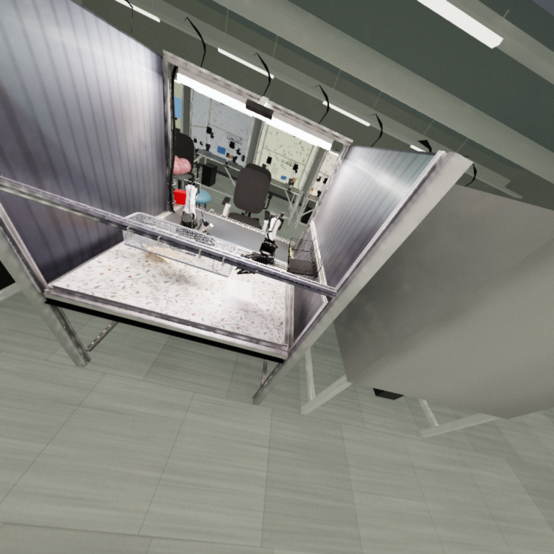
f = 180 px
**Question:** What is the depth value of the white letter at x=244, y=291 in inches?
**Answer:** 45.9 inches

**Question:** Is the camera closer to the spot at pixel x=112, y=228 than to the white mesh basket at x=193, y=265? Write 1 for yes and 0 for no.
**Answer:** 0

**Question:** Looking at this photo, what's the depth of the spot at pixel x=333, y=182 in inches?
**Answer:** 51.3 inches

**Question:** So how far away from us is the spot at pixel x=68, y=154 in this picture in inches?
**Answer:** 29.3 inches

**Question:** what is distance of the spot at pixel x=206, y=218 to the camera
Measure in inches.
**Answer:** 67.9 inches

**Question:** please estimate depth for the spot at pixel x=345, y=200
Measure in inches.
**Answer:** 38.2 inches

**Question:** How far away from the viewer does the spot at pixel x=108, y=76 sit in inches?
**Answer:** 31.1 inches

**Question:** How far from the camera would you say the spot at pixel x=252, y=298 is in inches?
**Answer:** 45.3 inches

